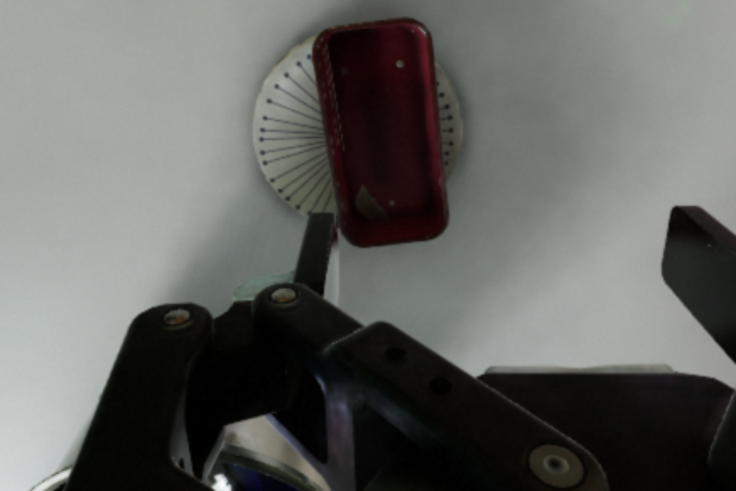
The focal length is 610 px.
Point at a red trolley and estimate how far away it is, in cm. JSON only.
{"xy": [390, 154], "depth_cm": 27.9}
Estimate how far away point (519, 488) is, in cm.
6.9
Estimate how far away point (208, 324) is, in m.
0.107
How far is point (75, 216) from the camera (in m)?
0.323
